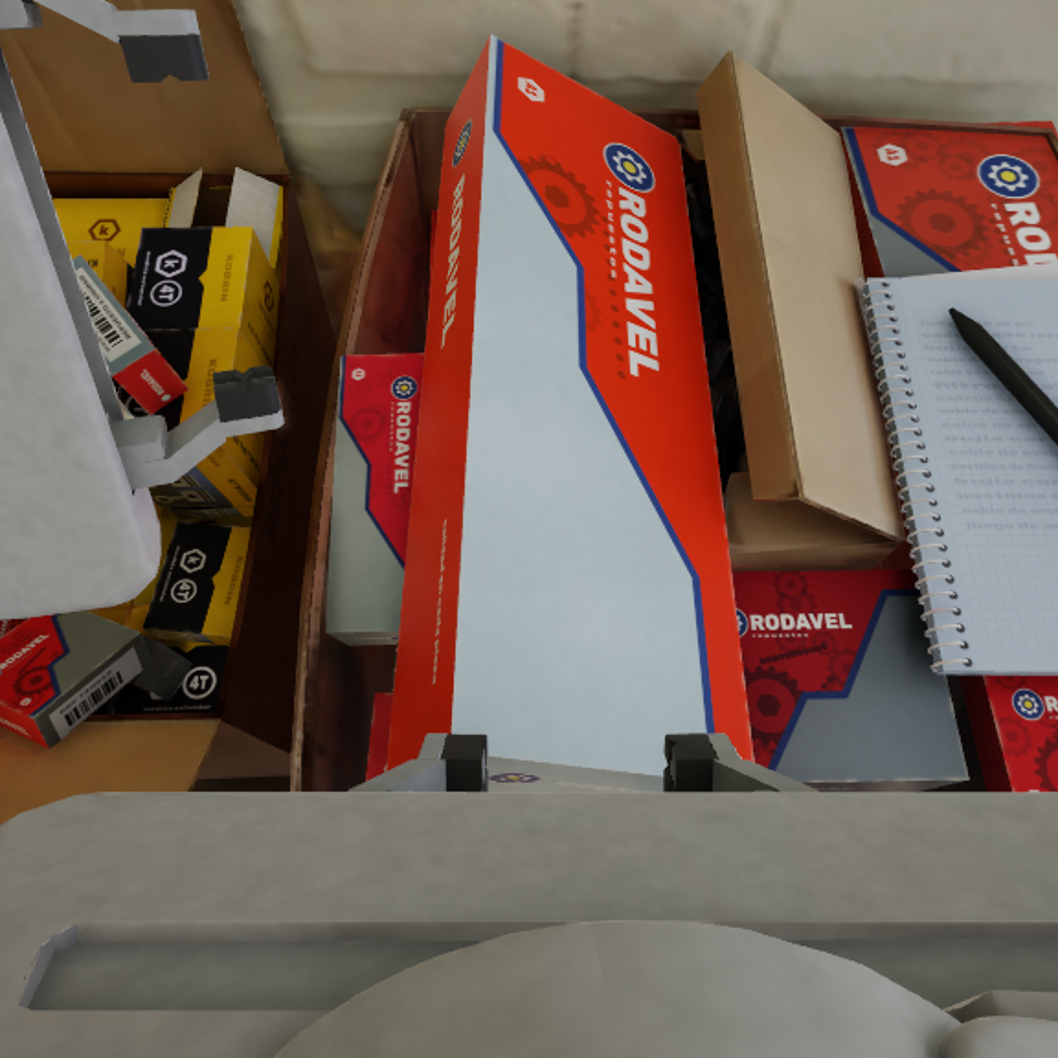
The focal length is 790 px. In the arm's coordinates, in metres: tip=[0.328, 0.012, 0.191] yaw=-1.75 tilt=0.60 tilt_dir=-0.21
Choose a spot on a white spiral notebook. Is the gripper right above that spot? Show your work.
White spiral notebook: at (1012, 566)
Going straight down, the gripper lands at: (554, 819)
Offset right in the picture ~ 0.199 m
Offset up in the picture ~ 0.101 m
Picture right, in the arm's axes = (cos(yaw), sin(yaw)) = (cos(-1.75), sin(-1.75)) = (-0.178, -0.984)
Picture up, in the arm's axes = (-sin(yaw), cos(yaw)) = (0.984, -0.178)
Move = offset right * picture right + offset up * picture up = 0.199 * (-0.178, -0.984) + 0.101 * (0.984, -0.178) = (0.064, -0.214) m
Target = tip + move = (0.328, 0.012) + (0.064, -0.214) = (0.392, -0.202) m
Length of the move = sqrt(0.064**2 + (-0.214)**2) = 0.223 m
Lined up (within 0.02 m)? 0.223 >= 0.02, so no
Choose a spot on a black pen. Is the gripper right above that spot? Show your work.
Black pen: at (994, 359)
Going straight down, the gripper lands at: (554, 819)
Offset right in the picture ~ 0.210 m
Offset up in the picture ~ 0.204 m
Picture right, in the arm's axes = (cos(yaw), sin(yaw)) = (cos(-1.75), sin(-1.75)) = (-0.178, -0.984)
Picture up, in the arm's axes = (-sin(yaw), cos(yaw)) = (0.984, -0.178)
Move = offset right * picture right + offset up * picture up = 0.210 * (-0.178, -0.984) + 0.204 * (0.984, -0.178) = (0.163, -0.243) m
Target = tip + move = (0.328, 0.012) + (0.163, -0.243) = (0.491, -0.231) m
Length of the move = sqrt(0.163**2 + (-0.243)**2) = 0.293 m
Lined up (within 0.02 m)? 0.293 >= 0.02, so no
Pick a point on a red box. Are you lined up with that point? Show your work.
Red box: at (939, 228)
Going straight down, the gripper lands at: (554, 819)
Offset right in the picture ~ 0.211 m
Offset up in the picture ~ 0.303 m
Picture right, in the arm's axes = (cos(yaw), sin(yaw)) = (cos(-1.75), sin(-1.75)) = (-0.178, -0.984)
Picture up, in the arm's axes = (-sin(yaw), cos(yaw)) = (0.984, -0.178)
Move = offset right * picture right + offset up * picture up = 0.211 * (-0.178, -0.984) + 0.303 * (0.984, -0.178) = (0.261, -0.262) m
Target = tip + move = (0.328, 0.012) + (0.261, -0.262) = (0.589, -0.250) m
Length of the move = sqrt(0.261**2 + (-0.262)**2) = 0.370 m
Lined up (within 0.02 m)? 0.370 >= 0.02, so no
